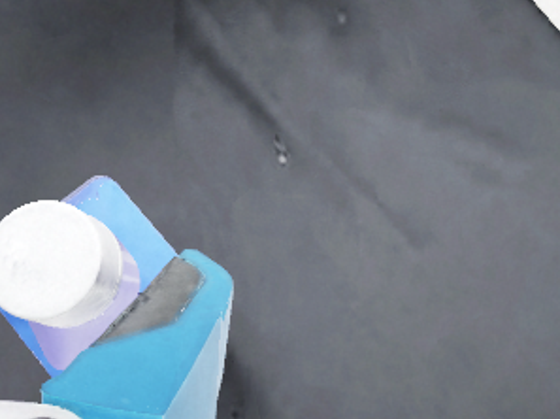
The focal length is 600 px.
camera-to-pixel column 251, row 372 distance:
368mm
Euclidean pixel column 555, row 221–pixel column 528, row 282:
46mm
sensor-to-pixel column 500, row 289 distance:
394mm
